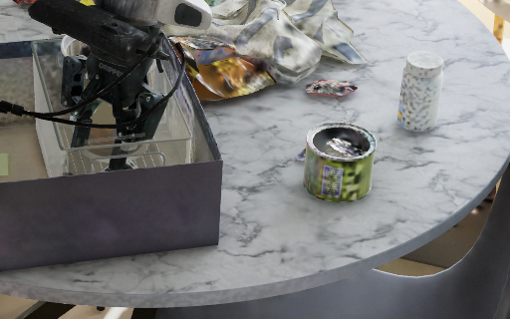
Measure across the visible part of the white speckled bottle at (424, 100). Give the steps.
Physical size ≈ 5.1 cm
Edges: (399, 97), (439, 103)
Size in pixels = √((439 − 399)² + (103 − 97)²) = 40 px
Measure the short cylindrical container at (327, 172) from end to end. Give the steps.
Physical size ≈ 8.2 cm
Edges: (305, 159), (373, 164)
Size in pixels = √((373 − 305)² + (164 − 159)²) = 68 px
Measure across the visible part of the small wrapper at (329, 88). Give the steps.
Physical size ≈ 7.0 cm
Edges: (306, 88), (357, 88)
Size in pixels = 357 − 306 = 51 px
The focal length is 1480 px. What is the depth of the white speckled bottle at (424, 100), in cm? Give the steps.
Depth = focal length × physical size / size in pixels = 1480 × 5.1 / 40 = 188.7 cm
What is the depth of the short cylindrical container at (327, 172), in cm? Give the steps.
Depth = focal length × physical size / size in pixels = 1480 × 8.2 / 68 = 178.5 cm
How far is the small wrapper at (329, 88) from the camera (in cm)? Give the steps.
Depth = focal length × physical size / size in pixels = 1480 × 7.0 / 51 = 203.1 cm
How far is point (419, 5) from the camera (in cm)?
222.7
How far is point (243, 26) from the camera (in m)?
2.006
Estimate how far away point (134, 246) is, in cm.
165.2
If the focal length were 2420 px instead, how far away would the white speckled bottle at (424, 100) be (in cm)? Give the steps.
Depth = focal length × physical size / size in pixels = 2420 × 5.1 / 40 = 308.6 cm
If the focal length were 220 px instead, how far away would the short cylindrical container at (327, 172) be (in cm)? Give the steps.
Depth = focal length × physical size / size in pixels = 220 × 8.2 / 68 = 26.5 cm
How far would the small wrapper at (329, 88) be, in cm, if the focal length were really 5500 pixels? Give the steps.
Depth = focal length × physical size / size in pixels = 5500 × 7.0 / 51 = 754.9 cm
